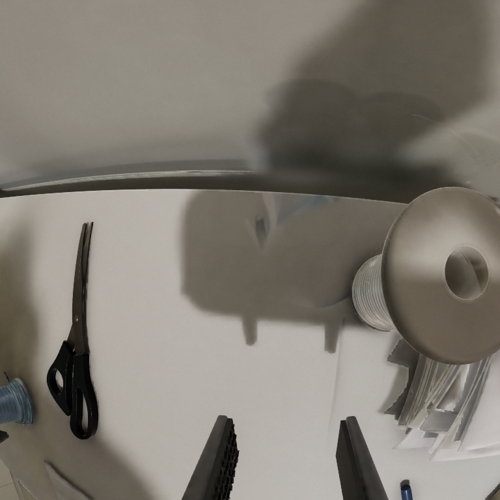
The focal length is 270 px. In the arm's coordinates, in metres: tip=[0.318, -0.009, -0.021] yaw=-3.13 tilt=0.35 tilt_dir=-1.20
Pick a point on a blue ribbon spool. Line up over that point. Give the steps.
Blue ribbon spool: pixel (18, 388)
Spot straight below the gripper: (301, 392)
Error right in the image ≈ -0.342 m
Error up in the image ≈ -0.073 m
Image right, in the arm's axes = (cos(yaw), sin(yaw)) = (cos(-3.13), sin(-3.13)) = (-1.000, -0.012)
Image up, in the arm's axes = (-sin(yaw), cos(yaw)) = (0.012, -1.000)
Move = error right × image right + error up × image up = -0.342 × (-1.000, -0.012) + (-0.073) × (0.012, -1.000) = (0.341, 0.077) m
Goal = tip + move = (0.318, -0.009) + (0.341, 0.077) = (0.659, 0.068) m
Length of the move = √(0.341² + 0.077²) = 0.350 m
Lined up before the move (within 0.02 m)? 0.350 ≥ 0.02, so no
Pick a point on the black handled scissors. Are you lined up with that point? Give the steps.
Black handled scissors: pixel (66, 404)
Spot straight below the gripper: (301, 392)
Error right in the image ≈ -0.229 m
Error up in the image ≈ -0.056 m
Image right, in the arm's axes = (cos(yaw), sin(yaw)) = (cos(-3.13), sin(-3.13)) = (-1.000, -0.012)
Image up, in the arm's axes = (-sin(yaw), cos(yaw)) = (0.012, -1.000)
Move = error right × image right + error up × image up = -0.229 × (-1.000, -0.012) + (-0.056) × (0.012, -1.000) = (0.228, 0.059) m
Goal = tip + move = (0.318, -0.009) + (0.228, 0.059) = (0.546, 0.050) m
Length of the move = √(0.228² + 0.059²) = 0.236 m
Lined up (within 0.02 m)? 0.236 ≥ 0.02, so no
